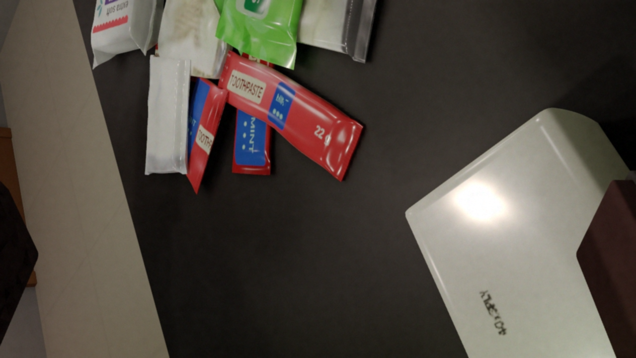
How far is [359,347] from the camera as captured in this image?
13.85 inches

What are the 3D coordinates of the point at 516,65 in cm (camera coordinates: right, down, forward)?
(9.7, -5.5, 28.7)

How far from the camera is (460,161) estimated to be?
0.307m

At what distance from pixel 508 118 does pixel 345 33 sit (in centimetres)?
12.0

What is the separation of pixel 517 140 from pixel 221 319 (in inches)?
11.87

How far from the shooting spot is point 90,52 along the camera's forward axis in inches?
26.75

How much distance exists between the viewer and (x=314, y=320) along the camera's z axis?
1.251 ft

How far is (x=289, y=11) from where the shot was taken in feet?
1.263

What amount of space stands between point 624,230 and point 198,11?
0.440m

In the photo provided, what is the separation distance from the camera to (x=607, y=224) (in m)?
0.093

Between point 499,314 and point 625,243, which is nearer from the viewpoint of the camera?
point 625,243

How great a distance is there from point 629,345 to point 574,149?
143 millimetres

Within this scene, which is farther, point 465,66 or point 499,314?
point 465,66

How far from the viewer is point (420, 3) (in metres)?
0.332

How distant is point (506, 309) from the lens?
231mm

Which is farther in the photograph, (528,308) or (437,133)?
(437,133)

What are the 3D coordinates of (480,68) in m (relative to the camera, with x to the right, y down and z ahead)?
(0.083, -0.057, 0.302)
